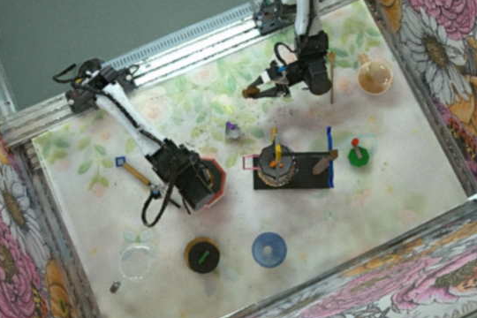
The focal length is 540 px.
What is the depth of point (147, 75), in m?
1.629
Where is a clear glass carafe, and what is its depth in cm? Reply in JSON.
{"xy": [132, 263], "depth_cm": 151.9}
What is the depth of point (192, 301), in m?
1.508
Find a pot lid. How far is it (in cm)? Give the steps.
Pixel: (208, 257)
Edge pixels: (204, 241), (204, 273)
Apparent size = 273 - 241 = 32 px
Real size ≈ 8.8 cm
Depth = focal length × real size / apparent size = 540 × 8.8 / 32 = 148.5 cm
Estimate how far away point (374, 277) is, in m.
1.296
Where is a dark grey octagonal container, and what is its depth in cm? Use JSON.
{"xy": [273, 148], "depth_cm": 139.7}
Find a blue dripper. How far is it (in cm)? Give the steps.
Pixel: (277, 246)
Edge pixels: (269, 232), (269, 268)
Apparent size = 268 - 232 = 36 px
Real size ≈ 9.6 cm
Depth = focal length × real size / apparent size = 540 × 9.6 / 36 = 144.0 cm
